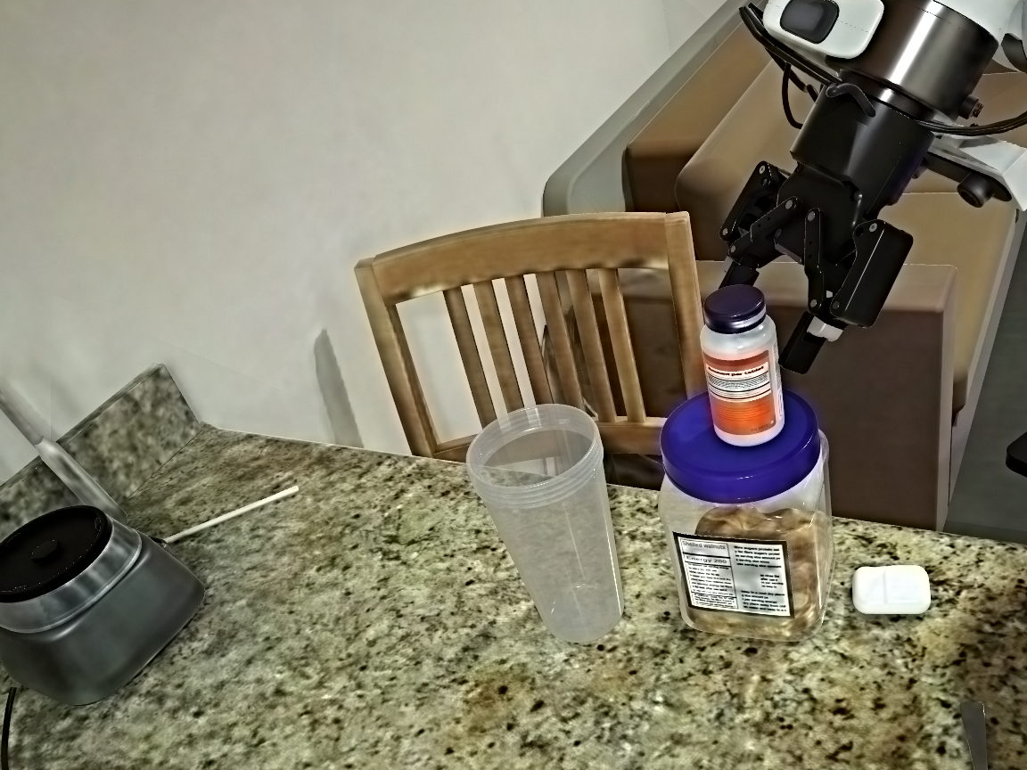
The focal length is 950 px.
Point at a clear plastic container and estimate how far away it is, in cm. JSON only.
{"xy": [554, 509], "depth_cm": 68.1}
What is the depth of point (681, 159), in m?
1.941
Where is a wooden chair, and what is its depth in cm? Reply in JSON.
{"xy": [421, 274], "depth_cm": 132.9}
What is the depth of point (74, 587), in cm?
84.2
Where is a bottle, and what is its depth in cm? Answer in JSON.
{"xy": [740, 405], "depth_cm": 64.4}
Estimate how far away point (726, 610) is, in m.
0.740
